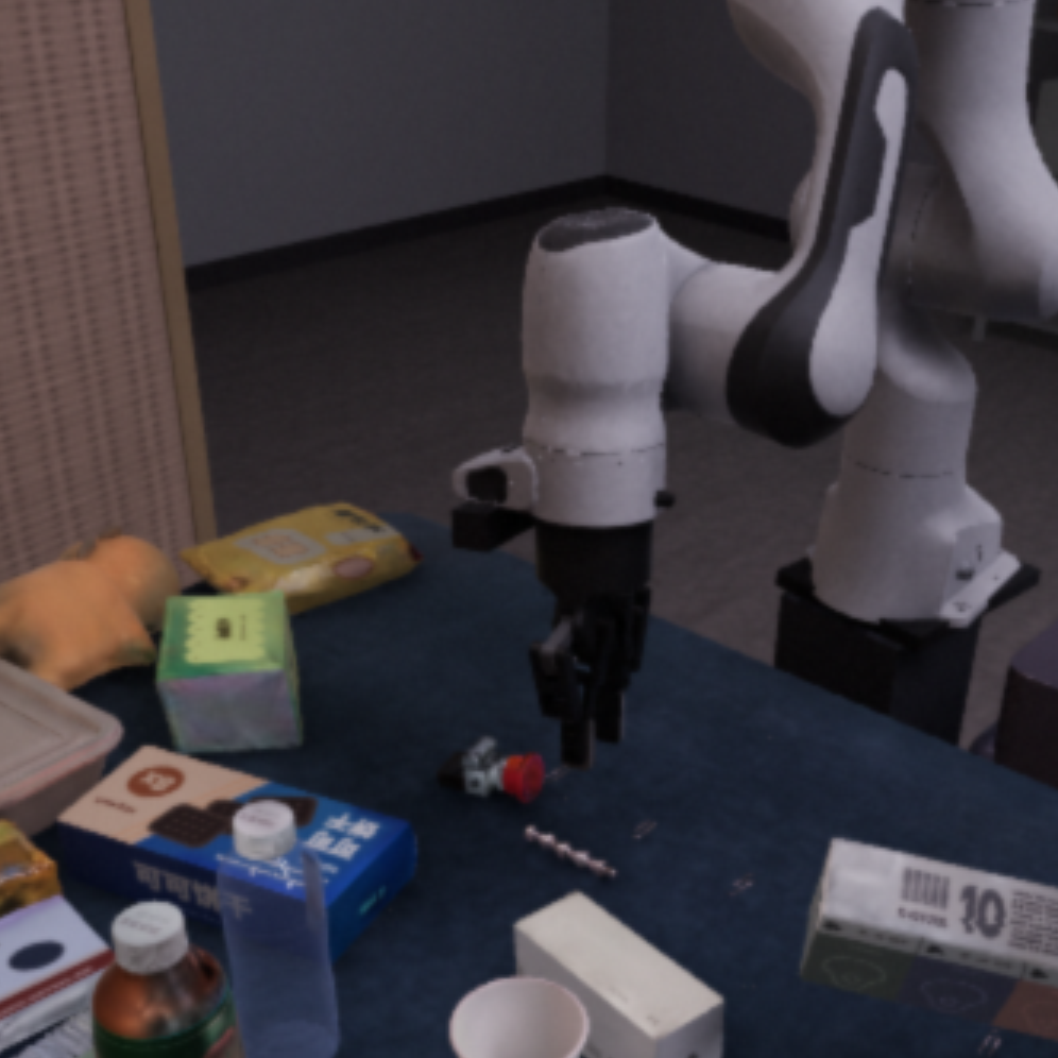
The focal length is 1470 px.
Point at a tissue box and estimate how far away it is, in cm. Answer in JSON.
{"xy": [218, 673], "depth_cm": 108.5}
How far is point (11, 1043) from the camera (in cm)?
86.2
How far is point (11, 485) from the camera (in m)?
1.484
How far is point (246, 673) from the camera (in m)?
1.088
